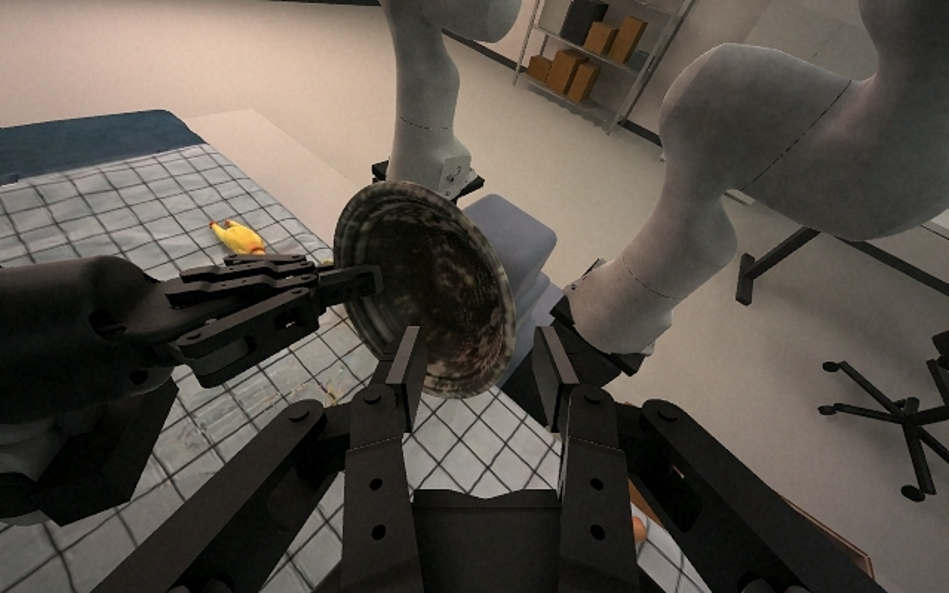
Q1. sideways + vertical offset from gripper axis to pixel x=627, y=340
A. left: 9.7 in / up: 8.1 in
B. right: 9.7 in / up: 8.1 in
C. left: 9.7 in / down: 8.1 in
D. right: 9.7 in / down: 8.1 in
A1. D

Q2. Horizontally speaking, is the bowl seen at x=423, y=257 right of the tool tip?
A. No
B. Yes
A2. A

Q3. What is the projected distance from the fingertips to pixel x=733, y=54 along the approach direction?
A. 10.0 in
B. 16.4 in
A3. A

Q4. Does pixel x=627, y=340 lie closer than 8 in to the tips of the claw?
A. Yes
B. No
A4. B

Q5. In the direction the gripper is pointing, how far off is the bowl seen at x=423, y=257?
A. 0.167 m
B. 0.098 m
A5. B

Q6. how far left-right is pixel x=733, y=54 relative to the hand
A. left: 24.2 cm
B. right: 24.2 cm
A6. B

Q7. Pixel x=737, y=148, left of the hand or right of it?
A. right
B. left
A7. A

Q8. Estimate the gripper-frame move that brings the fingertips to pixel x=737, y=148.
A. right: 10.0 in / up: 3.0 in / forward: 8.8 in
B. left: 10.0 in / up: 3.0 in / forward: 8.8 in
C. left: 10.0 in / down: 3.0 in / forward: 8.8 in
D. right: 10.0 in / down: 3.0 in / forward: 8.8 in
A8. A

